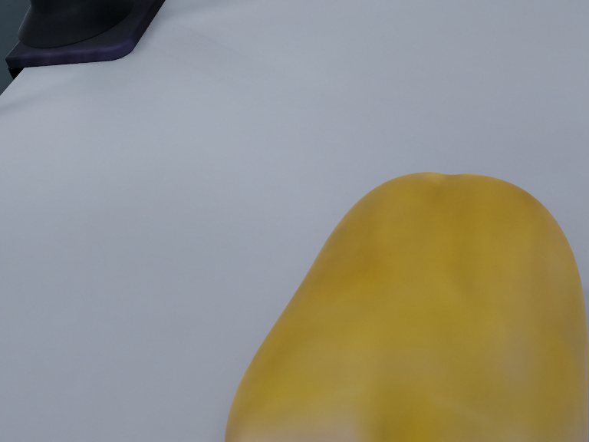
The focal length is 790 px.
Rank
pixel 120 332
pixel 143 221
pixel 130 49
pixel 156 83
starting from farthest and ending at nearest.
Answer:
pixel 130 49 > pixel 156 83 > pixel 143 221 > pixel 120 332

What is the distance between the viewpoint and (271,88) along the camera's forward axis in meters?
0.324

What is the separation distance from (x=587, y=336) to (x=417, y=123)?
14.4cm

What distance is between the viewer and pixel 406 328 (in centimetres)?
13.0

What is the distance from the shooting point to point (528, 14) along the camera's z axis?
1.073 ft

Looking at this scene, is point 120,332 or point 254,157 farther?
point 254,157

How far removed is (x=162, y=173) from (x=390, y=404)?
0.188m

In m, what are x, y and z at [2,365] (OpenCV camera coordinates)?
(-0.087, 0.043, 0.235)

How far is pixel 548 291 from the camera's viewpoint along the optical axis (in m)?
0.142

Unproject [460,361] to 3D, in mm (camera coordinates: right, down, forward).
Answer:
(26, 22, 125)

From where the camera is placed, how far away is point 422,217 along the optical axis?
0.506ft

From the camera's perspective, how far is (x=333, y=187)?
0.267 meters

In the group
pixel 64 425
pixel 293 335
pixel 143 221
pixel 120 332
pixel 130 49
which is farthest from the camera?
pixel 130 49

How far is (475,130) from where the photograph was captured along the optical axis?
27.5 cm

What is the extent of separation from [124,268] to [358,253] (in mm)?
128

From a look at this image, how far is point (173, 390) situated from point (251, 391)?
0.088 m

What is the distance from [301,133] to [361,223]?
14.1 cm

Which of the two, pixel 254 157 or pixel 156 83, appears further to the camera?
pixel 156 83

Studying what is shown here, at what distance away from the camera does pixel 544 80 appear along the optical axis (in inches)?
11.40

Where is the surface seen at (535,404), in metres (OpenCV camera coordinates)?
(0.037, 0.028, 0.123)

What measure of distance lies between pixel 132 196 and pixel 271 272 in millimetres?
73

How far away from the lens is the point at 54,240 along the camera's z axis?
0.276 metres

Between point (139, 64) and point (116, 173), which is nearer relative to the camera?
point (116, 173)
